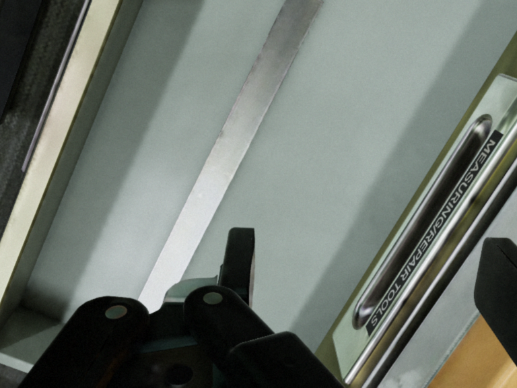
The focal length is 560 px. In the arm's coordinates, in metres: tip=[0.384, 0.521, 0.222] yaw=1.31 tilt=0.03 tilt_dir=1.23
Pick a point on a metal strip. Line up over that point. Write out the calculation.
Metal strip: pixel (291, 12)
Going straight down, the gripper lands at: (293, 89)
Offset right in the image ≈ -0.005 m
Offset up in the image ≈ 0.057 m
Image right, in the arm's axes = (cos(yaw), sin(yaw)) = (cos(1.31), sin(1.31)) = (0.258, 0.966)
Image up, in the arm's axes = (-sin(yaw), cos(yaw)) = (-0.966, 0.258)
Move = offset right × image right + offset up × image up = -0.005 × (0.258, 0.966) + 0.057 × (-0.966, 0.258) = (-0.056, 0.010) m
Target = tip + move = (0.384, 0.521) + (-0.056, 0.010) = (0.328, 0.531) m
Length of the move = √((-0.056)² + 0.010²) = 0.057 m
Lined up to begin with (within 0.02 m)? 0.057 ≥ 0.02, so no
